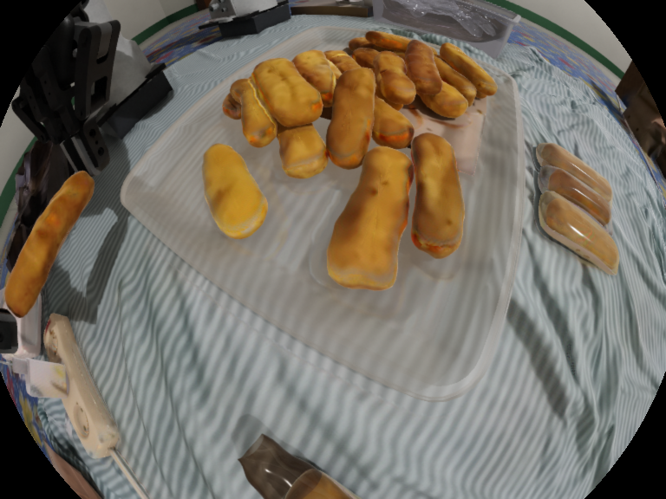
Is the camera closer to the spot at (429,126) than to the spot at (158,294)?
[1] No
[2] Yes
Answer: 1
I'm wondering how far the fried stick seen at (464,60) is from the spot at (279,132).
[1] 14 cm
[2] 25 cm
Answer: 2
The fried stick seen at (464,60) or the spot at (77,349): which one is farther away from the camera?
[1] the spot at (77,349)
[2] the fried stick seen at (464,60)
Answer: 2
